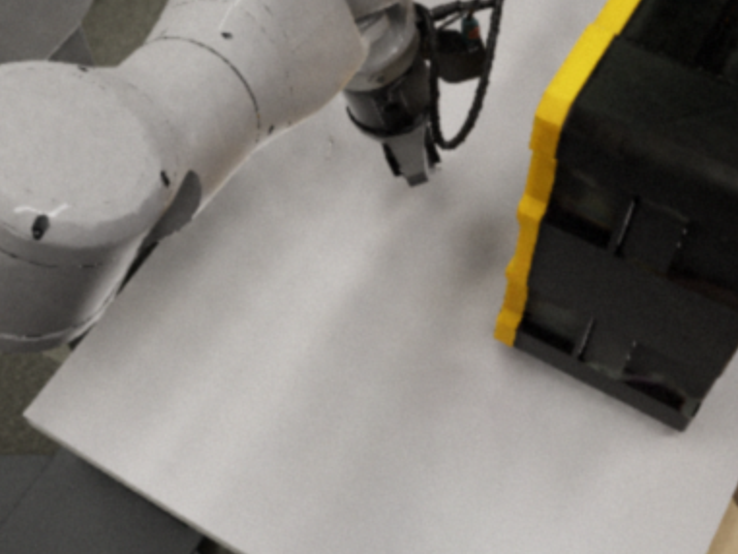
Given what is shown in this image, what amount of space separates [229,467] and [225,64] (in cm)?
37.8

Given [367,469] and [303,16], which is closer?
[303,16]

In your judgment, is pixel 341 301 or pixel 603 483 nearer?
pixel 603 483

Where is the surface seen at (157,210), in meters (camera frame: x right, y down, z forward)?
(-0.092, -0.029, 0.473)

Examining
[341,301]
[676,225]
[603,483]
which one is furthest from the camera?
[341,301]

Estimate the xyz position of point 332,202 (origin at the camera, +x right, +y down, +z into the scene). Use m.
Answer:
(-0.032, -0.064, 0.949)

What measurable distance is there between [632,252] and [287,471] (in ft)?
1.04

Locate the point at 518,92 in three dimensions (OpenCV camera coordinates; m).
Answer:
(0.135, -0.168, 1.003)

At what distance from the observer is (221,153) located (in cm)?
54.2

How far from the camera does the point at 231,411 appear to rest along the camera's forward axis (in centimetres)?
85.7

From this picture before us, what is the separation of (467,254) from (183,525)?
79.5 centimetres

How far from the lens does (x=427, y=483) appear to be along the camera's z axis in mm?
827

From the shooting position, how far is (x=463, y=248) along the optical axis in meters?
0.93

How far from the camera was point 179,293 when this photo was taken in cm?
90.8

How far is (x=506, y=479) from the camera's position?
0.83 meters

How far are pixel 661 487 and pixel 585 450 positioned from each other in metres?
0.06

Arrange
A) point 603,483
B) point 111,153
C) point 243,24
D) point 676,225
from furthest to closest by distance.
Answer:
point 603,483, point 676,225, point 243,24, point 111,153

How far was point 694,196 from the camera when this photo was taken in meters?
0.60

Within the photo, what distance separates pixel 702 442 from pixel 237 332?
1.210ft

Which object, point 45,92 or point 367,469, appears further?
point 367,469

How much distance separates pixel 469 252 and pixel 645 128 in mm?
337

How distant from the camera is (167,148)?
491mm

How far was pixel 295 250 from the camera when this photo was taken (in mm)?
926
